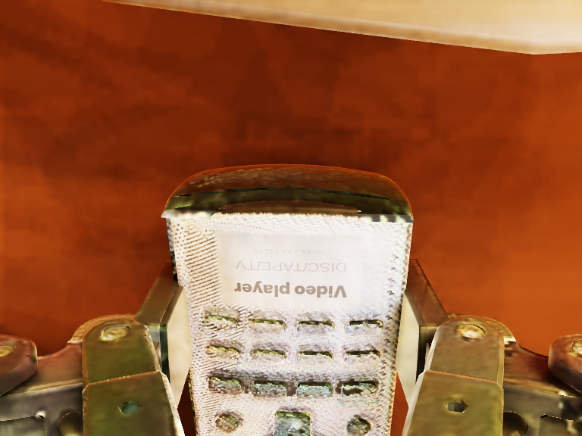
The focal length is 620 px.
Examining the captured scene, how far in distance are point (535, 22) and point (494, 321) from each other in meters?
0.071

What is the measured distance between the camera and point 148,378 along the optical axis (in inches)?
3.45

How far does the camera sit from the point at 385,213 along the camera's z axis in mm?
121

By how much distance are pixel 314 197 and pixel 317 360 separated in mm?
40

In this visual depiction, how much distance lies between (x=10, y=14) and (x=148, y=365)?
111 millimetres

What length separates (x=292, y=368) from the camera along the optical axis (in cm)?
14.4

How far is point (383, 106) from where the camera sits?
0.528 feet

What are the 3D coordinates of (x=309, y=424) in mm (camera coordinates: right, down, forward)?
(5, 50, 152)

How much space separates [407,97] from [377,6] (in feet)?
0.296

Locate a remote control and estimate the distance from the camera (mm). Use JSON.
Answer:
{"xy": [287, 257], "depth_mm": 127}

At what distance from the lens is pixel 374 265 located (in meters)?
0.128

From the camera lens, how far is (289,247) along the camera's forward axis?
0.126 m

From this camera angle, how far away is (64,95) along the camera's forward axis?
17.1 cm

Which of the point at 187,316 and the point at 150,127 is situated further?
the point at 150,127

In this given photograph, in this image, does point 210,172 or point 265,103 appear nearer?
point 210,172

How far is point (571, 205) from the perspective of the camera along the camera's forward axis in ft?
0.554

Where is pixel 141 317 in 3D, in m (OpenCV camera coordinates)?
(-0.029, 0.019, 0.120)

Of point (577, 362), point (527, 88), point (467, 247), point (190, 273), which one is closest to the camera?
point (577, 362)
